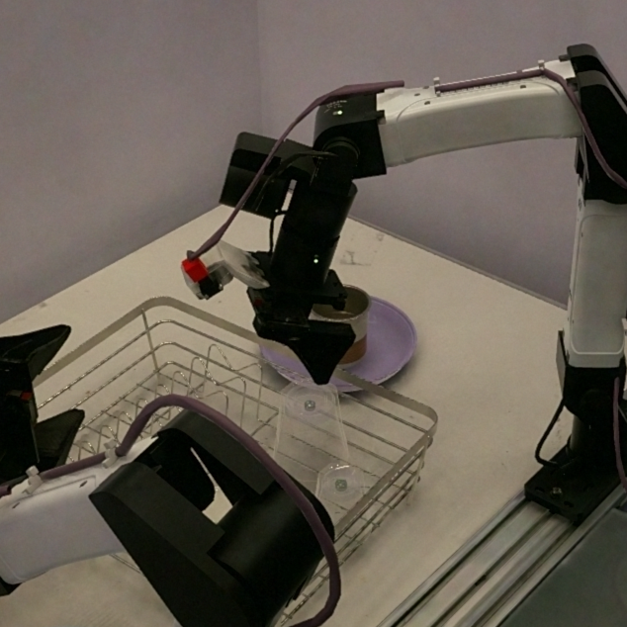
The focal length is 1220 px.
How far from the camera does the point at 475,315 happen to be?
5.185 feet

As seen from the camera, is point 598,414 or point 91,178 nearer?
point 598,414

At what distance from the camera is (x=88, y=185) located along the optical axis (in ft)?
5.450

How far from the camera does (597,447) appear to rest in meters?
1.281

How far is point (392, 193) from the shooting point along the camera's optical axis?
176.9cm

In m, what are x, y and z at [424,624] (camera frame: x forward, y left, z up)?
(1.159, -0.106, -0.296)

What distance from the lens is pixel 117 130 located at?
5.453ft

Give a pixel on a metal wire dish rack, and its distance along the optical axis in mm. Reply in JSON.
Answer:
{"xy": [130, 315], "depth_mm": 1409}

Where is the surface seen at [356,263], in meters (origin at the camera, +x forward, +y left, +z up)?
(1.687, -0.060, 0.069)

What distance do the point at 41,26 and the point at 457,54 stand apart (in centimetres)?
53.2

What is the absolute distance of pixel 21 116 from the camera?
1.531 meters

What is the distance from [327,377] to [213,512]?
180 mm

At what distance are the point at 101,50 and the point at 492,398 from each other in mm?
676

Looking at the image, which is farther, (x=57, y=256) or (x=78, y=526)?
(x=57, y=256)

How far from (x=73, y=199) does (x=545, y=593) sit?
2.748ft

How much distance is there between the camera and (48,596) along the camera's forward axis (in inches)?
47.35

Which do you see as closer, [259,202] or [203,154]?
[259,202]

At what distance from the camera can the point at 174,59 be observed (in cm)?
169.2
